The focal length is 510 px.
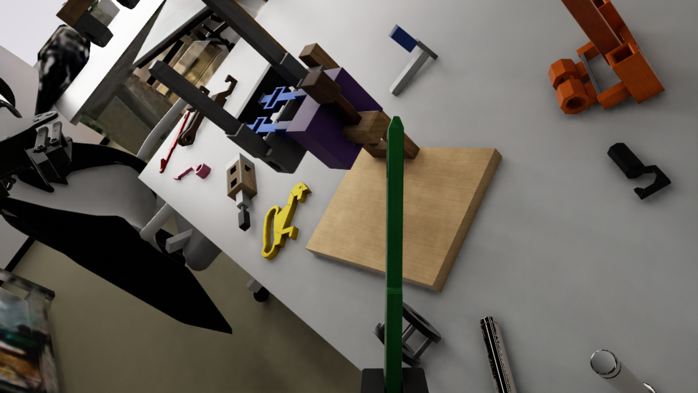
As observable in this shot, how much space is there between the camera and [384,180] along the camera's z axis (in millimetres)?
486

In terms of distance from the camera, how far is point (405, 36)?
0.536 metres

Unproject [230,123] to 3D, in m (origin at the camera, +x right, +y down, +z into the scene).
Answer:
(-0.084, -0.052, 0.362)

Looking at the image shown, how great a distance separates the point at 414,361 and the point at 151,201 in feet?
4.661

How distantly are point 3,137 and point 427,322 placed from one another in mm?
330

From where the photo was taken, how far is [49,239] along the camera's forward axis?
1.131 meters

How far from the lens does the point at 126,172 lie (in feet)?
5.045

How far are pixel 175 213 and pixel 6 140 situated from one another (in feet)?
4.006

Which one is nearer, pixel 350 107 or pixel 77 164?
pixel 350 107

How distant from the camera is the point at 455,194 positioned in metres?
0.414

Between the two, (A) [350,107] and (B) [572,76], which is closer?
(A) [350,107]

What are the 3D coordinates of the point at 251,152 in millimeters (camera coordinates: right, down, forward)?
(-72, -33, 379)

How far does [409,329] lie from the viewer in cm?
34.6

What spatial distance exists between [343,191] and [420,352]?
207 mm

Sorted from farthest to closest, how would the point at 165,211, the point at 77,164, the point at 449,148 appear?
the point at 77,164
the point at 165,211
the point at 449,148

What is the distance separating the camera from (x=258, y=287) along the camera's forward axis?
1768 millimetres

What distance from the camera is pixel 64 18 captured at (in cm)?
35.9
